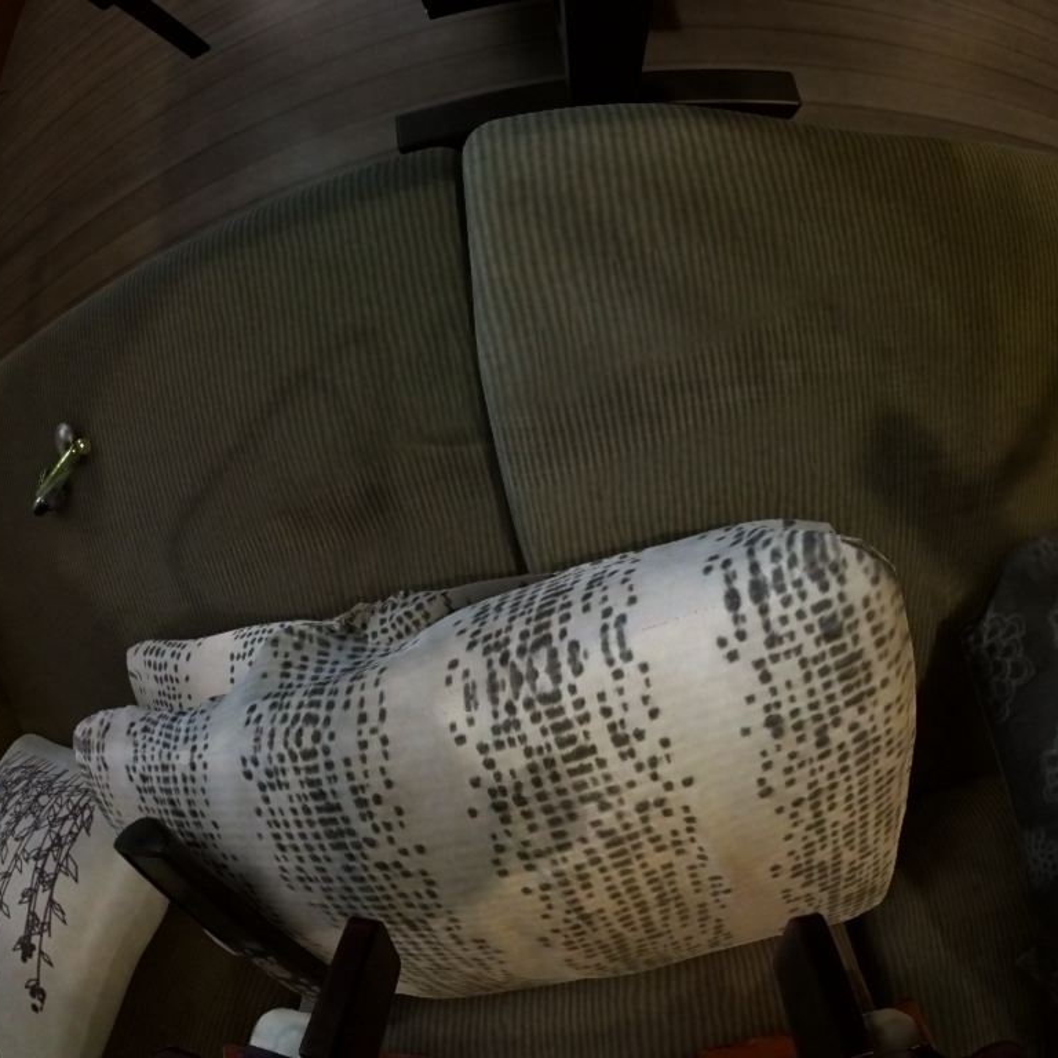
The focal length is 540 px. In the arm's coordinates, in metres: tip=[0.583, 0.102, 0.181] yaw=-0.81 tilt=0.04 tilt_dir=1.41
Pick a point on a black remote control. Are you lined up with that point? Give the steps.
Black remote control: pixel (167, 868)
Going straight down, the gripper lands at: (588, 663)
Error right in the picture ~ -0.215 m
Error up in the picture ~ -0.107 m
Picture right, in the arm's axes = (cos(yaw), sin(yaw)) = (cos(-0.81), sin(-0.81)) = (0.689, -0.724)
Picture up, in the arm's axes = (-sin(yaw), cos(yaw)) = (0.724, 0.689)
Move = error right * picture right + error up * picture up = -0.215 * (0.689, -0.724) + (-0.107) * (0.724, 0.689) = (-0.226, 0.082) m
Target = tip + move = (0.583, 0.102) + (-0.226, 0.082) = (0.357, 0.184) m
Distance to move = sqrt((-0.226)**2 + 0.082**2) = 0.240 m
Lined up (within 0.02 m)? 0.240 >= 0.02, so no
